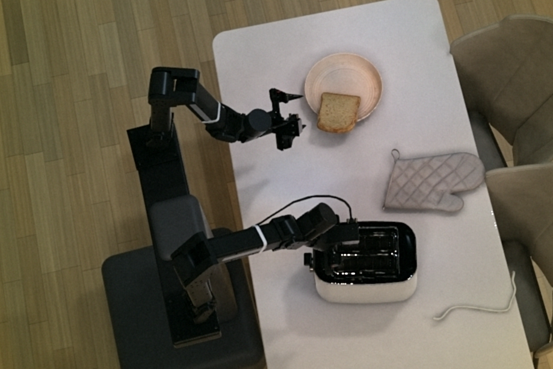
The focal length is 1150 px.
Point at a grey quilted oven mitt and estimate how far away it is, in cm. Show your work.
Location: (422, 182)
Edges: (390, 179), (481, 184)
Size in the image = √((481 - 390)² + (184 - 179)²) = 91 px
Actual size ≈ 25.7 cm
Distance = focal length · actual size / size in the image = 1150 · 25.7 / 91 = 324.8 cm
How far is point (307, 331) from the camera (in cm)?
312.2
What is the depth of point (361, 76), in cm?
338.2
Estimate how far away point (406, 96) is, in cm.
336.4
